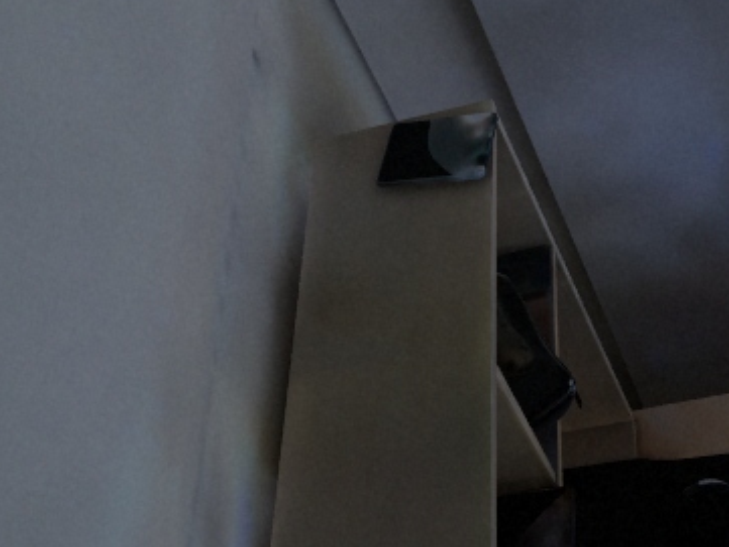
1. Check: the surface at x=126, y=160 nearer than 1 m to camera? Yes or no?
no
2. I'd like to know which is nearer the camera: the surface at x=118, y=142 or the surface at x=721, y=1.
surface at x=118, y=142
3. the depth at the surface at x=655, y=116 in meters? A rough figure will do. Number only.
2.4
4. Using depth, how far is the surface at x=655, y=116 from the surface at x=126, y=160 in meters? A rough figure will do. Number only.
1.1
5. Does the surface at x=437, y=223 lie farther from the camera than the surface at x=554, y=194? Yes or no?
no
6. What is the distance between the camera and the surface at x=344, y=535 in meters? A rough figure will do. Number only.
1.6
